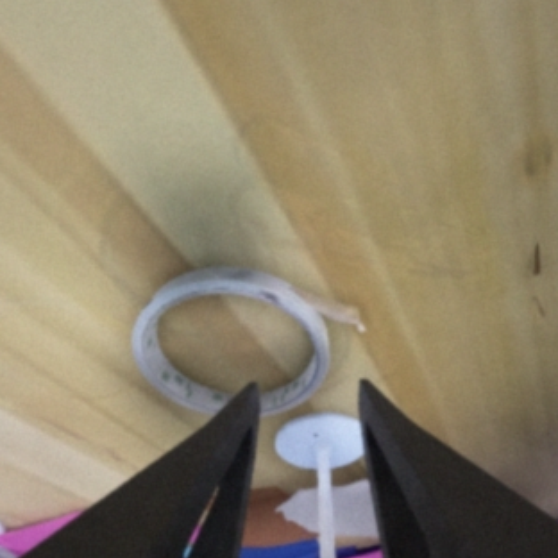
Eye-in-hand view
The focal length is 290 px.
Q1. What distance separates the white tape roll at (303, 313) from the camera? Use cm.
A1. About 12.5 cm

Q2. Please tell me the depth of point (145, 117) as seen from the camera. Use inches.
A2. About 4.1 in

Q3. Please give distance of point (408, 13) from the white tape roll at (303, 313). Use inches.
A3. About 4.1 in

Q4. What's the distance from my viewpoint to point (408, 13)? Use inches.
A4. About 3.2 in

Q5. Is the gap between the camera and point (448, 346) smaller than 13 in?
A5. Yes

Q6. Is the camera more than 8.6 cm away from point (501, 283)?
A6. Yes

